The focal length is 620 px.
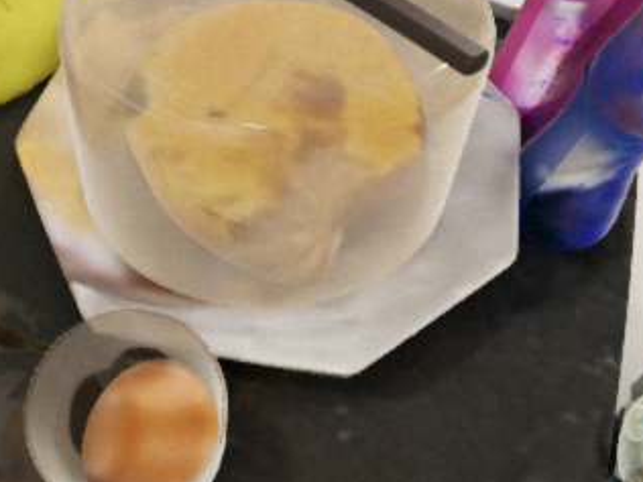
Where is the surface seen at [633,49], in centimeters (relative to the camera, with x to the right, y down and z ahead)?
(14.9, -9.8, 26.7)

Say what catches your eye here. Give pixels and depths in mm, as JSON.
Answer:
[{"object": "cake container", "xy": [279, 161], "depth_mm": 233}, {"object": "translucent cup", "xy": [161, 391], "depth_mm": 266}]

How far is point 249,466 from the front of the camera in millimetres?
282

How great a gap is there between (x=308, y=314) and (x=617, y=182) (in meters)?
0.190

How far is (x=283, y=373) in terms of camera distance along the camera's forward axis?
1.021 feet

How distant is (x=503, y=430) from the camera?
300 mm

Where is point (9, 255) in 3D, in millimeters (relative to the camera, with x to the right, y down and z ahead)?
(-187, 5, 339)

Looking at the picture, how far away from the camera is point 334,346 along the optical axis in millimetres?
291

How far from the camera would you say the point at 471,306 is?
34.2 centimetres

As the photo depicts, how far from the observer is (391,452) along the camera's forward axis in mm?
290

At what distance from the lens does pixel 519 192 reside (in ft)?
1.188

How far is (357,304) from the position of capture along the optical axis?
313mm
